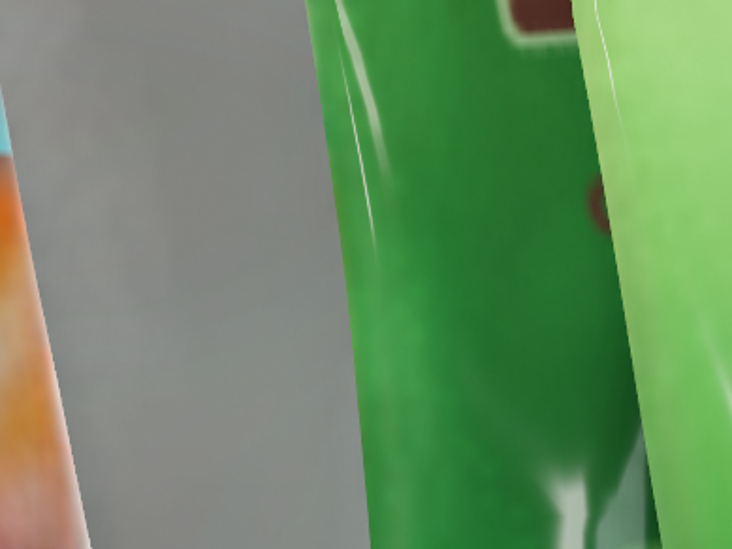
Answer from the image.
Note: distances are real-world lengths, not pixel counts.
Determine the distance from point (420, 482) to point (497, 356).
1.0 cm

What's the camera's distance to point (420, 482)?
7.3 cm

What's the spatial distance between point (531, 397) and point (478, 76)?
2.1 cm

